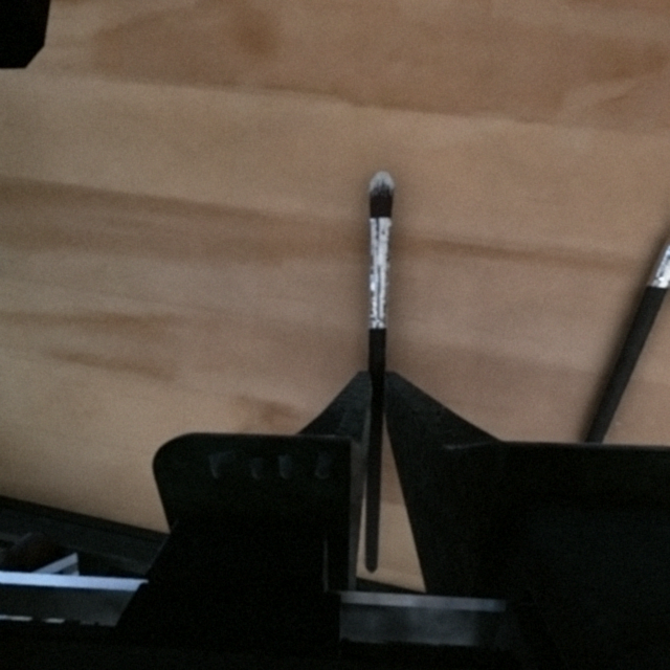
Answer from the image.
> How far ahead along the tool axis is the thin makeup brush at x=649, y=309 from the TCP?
1.5 centimeters.
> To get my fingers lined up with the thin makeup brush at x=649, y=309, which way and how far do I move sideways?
10.6 centimeters right.
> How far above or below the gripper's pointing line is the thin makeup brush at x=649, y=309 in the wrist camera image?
2.8 centimeters up.
